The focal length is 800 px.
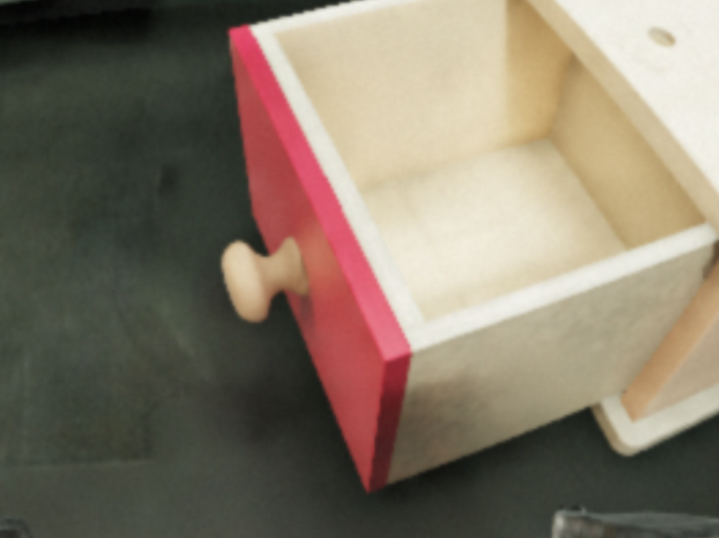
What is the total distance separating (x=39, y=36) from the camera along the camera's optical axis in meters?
0.356

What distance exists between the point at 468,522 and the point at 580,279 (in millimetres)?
100

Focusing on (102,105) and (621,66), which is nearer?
(621,66)

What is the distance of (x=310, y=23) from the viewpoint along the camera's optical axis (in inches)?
8.73

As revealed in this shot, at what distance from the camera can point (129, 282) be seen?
0.278m

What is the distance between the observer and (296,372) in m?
0.262

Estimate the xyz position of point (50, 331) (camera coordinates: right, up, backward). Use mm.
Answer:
(-108, -22, -263)

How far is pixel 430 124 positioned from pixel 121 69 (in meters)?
0.153

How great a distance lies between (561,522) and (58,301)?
0.739 ft

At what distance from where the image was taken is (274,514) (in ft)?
0.766

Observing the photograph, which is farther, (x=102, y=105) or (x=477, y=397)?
(x=102, y=105)

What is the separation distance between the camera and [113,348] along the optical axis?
0.262m

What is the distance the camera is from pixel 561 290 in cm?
17.2

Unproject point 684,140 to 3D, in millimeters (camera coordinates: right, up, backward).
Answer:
(80, 31, -184)

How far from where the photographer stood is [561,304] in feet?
0.568

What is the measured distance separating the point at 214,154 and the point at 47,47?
113 millimetres
